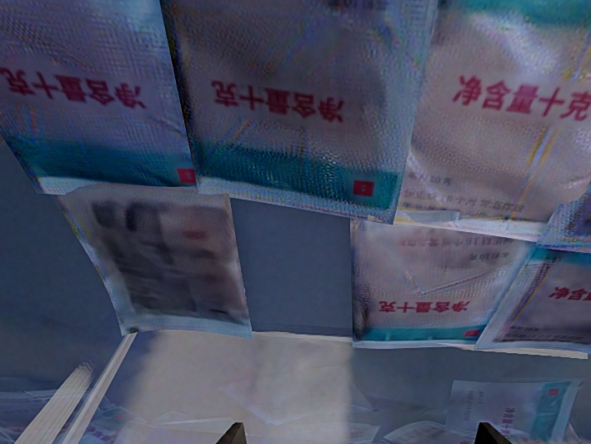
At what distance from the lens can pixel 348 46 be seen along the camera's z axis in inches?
4.02

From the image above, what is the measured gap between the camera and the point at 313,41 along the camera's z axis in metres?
0.104

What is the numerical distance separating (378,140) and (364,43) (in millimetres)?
31

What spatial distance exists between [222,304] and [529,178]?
165 mm

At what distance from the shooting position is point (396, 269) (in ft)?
0.489

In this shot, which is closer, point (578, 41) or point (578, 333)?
point (578, 41)

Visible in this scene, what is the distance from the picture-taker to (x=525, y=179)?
0.372ft

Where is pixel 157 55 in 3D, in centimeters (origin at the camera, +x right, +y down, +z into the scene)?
(-4.3, -5.3, 11.7)

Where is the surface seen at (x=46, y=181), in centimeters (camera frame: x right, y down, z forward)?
(-10.5, -1.6, 15.7)

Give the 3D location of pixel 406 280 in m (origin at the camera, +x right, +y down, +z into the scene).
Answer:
(0.057, 0.029, 0.151)

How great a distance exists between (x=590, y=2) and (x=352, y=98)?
0.070 metres

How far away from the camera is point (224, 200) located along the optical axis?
147mm

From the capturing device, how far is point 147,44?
11.6 centimetres

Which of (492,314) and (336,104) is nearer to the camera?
(336,104)

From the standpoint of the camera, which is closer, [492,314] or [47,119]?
[47,119]

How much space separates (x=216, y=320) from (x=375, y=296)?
0.102 meters

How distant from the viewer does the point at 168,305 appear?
202mm

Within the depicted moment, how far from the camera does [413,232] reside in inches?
5.47

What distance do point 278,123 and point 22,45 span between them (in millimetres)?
84

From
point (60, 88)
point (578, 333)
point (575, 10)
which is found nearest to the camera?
point (575, 10)

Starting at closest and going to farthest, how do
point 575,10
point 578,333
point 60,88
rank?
point 575,10 < point 60,88 < point 578,333

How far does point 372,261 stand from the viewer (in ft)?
0.491

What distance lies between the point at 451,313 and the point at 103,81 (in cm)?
18.1
